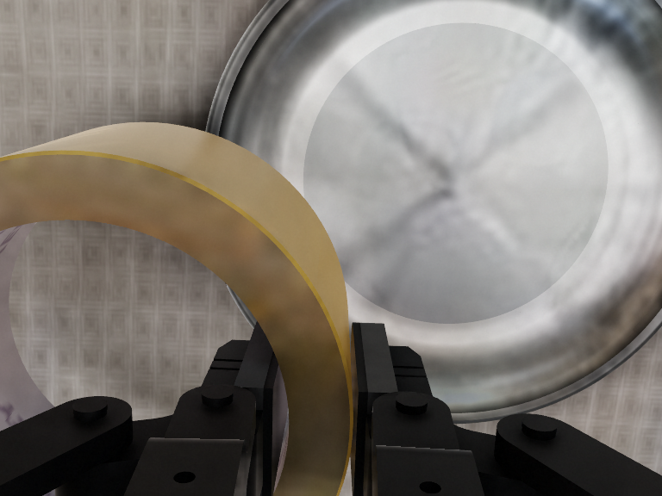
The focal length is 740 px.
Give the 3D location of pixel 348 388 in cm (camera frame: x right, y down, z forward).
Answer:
(0.3, 2.5, 13.2)

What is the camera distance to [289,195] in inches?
6.42

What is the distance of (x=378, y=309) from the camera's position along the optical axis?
0.717 ft

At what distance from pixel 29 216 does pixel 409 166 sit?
0.11m

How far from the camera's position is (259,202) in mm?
137

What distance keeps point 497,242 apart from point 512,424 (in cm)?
10.9

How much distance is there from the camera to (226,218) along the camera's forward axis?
0.12 meters

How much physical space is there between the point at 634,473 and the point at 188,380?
15.3cm

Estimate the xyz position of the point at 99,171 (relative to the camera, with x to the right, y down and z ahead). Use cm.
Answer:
(-3.8, -1.3, 12.2)

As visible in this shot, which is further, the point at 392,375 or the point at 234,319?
the point at 234,319

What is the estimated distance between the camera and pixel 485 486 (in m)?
0.11

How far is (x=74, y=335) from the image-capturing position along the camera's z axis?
22.3 cm

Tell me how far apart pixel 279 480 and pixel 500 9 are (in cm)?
13.4

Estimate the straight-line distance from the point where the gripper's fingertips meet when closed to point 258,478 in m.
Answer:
0.04

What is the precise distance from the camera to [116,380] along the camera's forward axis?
227 mm

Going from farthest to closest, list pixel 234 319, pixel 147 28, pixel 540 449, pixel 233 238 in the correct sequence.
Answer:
pixel 234 319 → pixel 147 28 → pixel 233 238 → pixel 540 449

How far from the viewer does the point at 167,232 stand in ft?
0.41

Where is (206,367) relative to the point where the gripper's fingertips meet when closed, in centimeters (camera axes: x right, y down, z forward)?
(-3.5, 1.0, 7.2)

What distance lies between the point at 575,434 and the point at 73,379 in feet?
0.54

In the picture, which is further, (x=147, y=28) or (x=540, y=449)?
(x=147, y=28)

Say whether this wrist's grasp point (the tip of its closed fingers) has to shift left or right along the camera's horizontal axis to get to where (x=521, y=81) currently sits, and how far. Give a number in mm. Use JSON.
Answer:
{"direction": "right", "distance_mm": 55}

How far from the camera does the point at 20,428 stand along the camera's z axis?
0.10m

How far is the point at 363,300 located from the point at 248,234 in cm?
9.8

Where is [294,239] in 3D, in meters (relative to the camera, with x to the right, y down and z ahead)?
(-0.007, -0.002, 0.137)

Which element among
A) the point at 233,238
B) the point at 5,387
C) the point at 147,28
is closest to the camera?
the point at 233,238

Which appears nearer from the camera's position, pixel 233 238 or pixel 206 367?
pixel 233 238

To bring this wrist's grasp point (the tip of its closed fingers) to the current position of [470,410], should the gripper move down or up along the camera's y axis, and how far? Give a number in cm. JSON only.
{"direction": "down", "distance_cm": 2.0}
